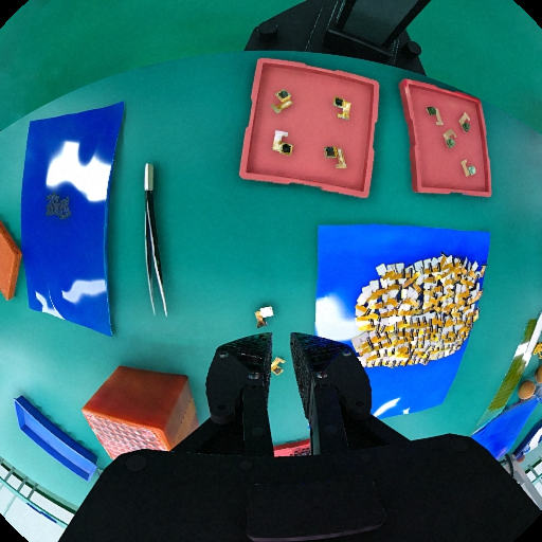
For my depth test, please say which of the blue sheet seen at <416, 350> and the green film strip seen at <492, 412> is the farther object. the green film strip
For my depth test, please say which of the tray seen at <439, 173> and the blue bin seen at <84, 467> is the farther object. the blue bin
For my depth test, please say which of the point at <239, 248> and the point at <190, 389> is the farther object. the point at <190, 389>
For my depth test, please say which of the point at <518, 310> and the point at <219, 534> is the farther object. the point at <518, 310>
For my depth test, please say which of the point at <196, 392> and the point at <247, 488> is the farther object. the point at <196, 392>
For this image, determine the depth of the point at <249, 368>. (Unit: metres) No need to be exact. 0.10 m
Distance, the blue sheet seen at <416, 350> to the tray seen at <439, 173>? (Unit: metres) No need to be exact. 0.18 m
